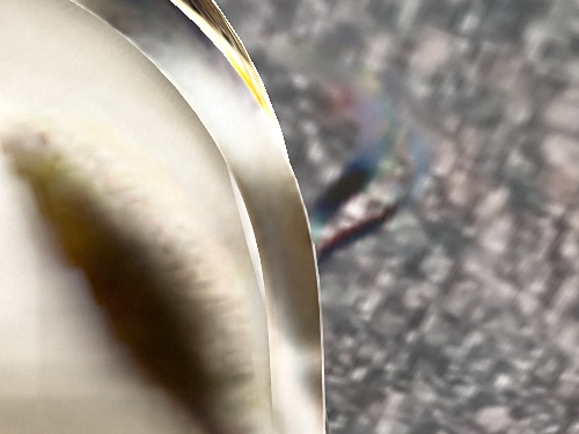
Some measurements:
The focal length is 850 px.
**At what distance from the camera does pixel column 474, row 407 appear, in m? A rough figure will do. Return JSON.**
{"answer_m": 0.32}

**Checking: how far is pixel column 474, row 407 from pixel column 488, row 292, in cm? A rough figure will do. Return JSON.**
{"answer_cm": 5}

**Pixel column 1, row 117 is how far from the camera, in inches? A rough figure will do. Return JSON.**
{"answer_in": 3}

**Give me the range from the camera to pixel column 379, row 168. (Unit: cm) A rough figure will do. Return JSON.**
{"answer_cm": 26}

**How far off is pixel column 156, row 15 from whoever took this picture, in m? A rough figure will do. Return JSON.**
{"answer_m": 0.06}

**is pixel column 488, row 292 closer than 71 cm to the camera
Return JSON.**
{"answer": true}

